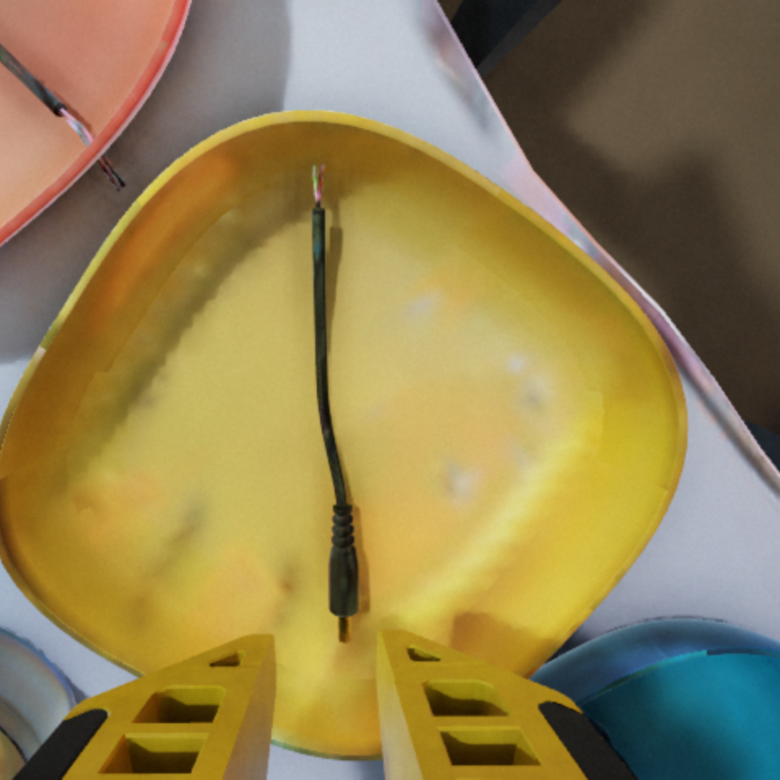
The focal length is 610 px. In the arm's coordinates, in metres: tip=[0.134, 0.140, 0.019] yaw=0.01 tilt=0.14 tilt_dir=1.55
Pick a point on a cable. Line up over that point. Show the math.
Cable: pixel (2, 57)
Going straight down, the gripper lands at: (329, 520)
Offset right in the image ≈ -0.074 m
Offset up in the image ≈ 0.118 m
Image right, in the arm's axes = (cos(yaw), sin(yaw)) = (cos(0.01), sin(0.01)) = (1.000, 0.010)
Image up, in the arm's axes = (-sin(yaw), cos(yaw)) = (-0.010, 1.000)
Move = offset right · image right + offset up · image up = -0.074 · (1.000, 0.010) + 0.118 · (-0.010, 1.000) = (-0.075, 0.117) m
New position = tip + move = (0.134, 0.140) + (-0.075, 0.117) = (0.059, 0.257) m
Distance to move = √((-0.075)² + 0.117²) = 0.139 m
Lined up before moving (within 0.02 m)? 0.139 ≥ 0.02, so no
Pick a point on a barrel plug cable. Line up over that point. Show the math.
Barrel plug cable: pixel (340, 561)
Going straight down, the gripper lands at: (329, 520)
Offset right in the image ≈ 0.003 m
Offset up in the image ≈ -0.007 m
Image right, in the arm's axes = (cos(yaw), sin(yaw)) = (cos(0.01), sin(0.01)) = (1.000, 0.010)
Image up, in the arm's axes = (-sin(yaw), cos(yaw)) = (-0.010, 1.000)
Move = offset right · image right + offset up · image up = 0.003 · (1.000, 0.010) + (-0.007) · (-0.010, 1.000) = (0.003, -0.007) m
New position = tip + move = (0.134, 0.140) + (0.003, -0.007) = (0.137, 0.133) m
Distance to move = √(0.003² + (-0.007)²) = 0.008 m
Lined up before moving (within 0.02 m)? 0.008 < 0.02, so yes
